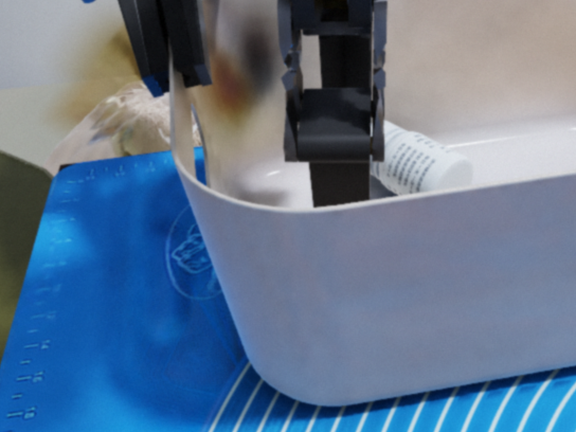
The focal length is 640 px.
Q: From where this photo was taken, how far away is point [212, 154] in centimeters?
A: Roughly 33.9 centimetres.
Q: hey which is further back, point [569, 162] or point [189, 35]
A: Point [569, 162].
Q: Report the depth value at point [460, 361]. Measure in centimeters.
A: Roughly 24.9 centimetres.
Q: How much more depth does point [415, 29] have than point [159, 1] in centimeters?
A: Roughly 7.0 centimetres.
Q: Could you estimate how far point [357, 235] is from the camera in centimeters?
A: Roughly 19.4 centimetres.
Q: Any idea how far point [212, 154] is from point [189, 35] in centimeters?
A: Roughly 8.3 centimetres.
